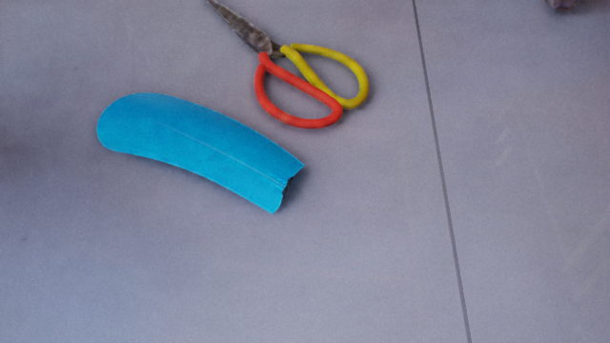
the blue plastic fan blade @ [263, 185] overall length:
16.3 cm
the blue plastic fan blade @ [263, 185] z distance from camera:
45.9 cm
